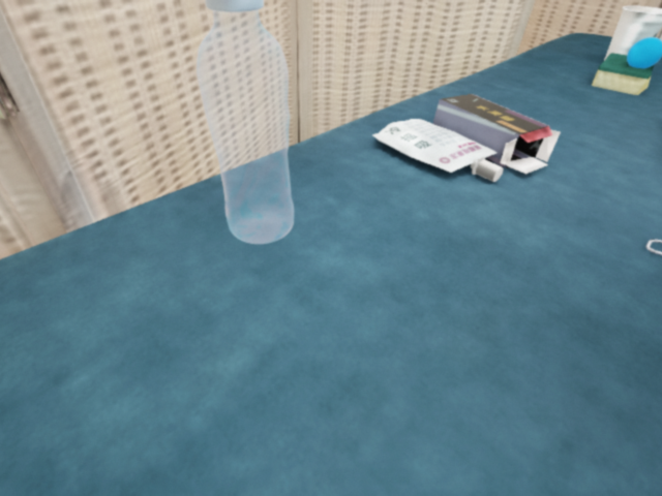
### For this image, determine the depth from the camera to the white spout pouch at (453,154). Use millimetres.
~391 millimeters

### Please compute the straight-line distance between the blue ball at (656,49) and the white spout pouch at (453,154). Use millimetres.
~462 millimeters

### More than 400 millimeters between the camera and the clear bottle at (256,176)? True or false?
false

